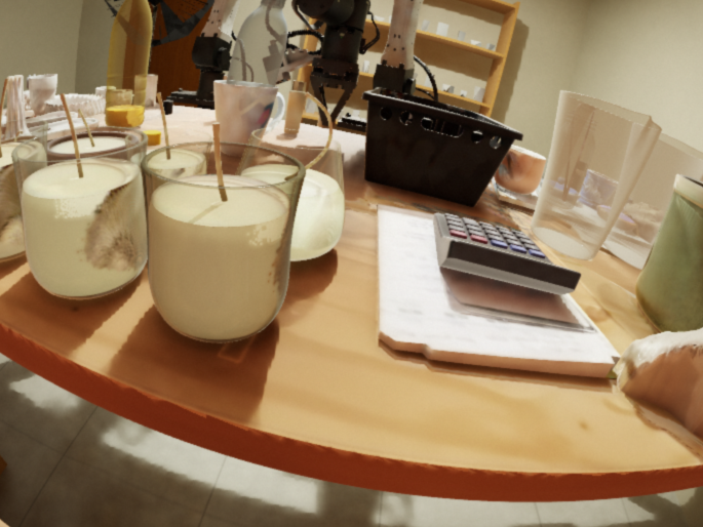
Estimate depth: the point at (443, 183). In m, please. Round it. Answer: Roughly 0.43 m.
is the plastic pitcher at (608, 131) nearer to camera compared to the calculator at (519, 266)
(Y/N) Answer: N.
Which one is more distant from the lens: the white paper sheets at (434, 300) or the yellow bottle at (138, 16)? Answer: The yellow bottle.
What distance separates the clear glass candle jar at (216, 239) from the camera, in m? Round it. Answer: Roughly 0.14 m.
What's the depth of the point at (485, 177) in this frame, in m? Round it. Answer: Roughly 0.42 m.
